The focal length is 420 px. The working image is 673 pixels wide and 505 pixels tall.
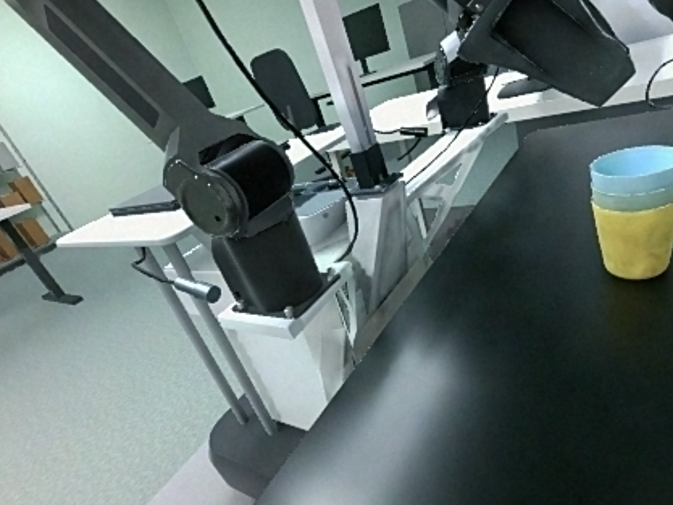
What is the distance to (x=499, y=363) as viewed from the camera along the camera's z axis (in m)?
0.37

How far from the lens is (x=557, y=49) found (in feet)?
0.62

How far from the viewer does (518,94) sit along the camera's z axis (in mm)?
1126

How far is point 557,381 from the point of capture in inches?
12.93

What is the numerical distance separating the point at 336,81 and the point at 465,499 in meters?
0.53

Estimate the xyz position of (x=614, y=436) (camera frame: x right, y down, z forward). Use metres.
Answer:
(0.197, 0.131, 0.271)

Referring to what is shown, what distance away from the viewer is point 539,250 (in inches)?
20.04

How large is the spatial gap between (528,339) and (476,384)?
7.3cm

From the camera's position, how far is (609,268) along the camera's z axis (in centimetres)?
41.7

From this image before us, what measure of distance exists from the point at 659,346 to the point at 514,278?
0.562 feet

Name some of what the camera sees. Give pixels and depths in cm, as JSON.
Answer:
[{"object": "yellow cup", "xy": [644, 258], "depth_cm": 38.1}, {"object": "light blue cup", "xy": [643, 170], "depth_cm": 40.0}]

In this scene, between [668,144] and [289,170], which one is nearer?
[289,170]

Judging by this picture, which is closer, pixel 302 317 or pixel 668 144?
pixel 302 317

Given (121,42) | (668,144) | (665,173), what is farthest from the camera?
(668,144)

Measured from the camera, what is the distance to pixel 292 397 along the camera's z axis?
3.160ft

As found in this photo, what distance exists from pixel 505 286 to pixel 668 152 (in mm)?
201

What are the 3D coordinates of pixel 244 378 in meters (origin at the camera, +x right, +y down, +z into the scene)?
(-0.204, 0.300, 0.984)

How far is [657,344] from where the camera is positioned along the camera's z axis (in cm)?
32.5
